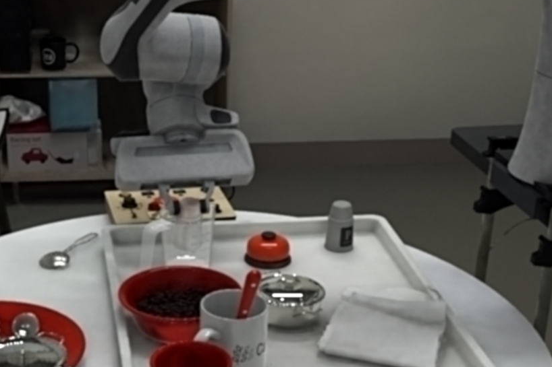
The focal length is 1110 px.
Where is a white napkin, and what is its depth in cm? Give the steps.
Position in the image: (397, 332)
Edge pixels: (333, 314), (441, 335)
Span in the image = sqrt((441 - 333)**2 + (335 - 314)**2) = 110 px
Real span ~ 14.2 cm
Depth = focal length * real span / span in the image = 1110 * 14.2 / 110 = 143.3 cm
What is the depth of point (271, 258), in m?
1.628
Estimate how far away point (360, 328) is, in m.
1.408
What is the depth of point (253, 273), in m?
1.229
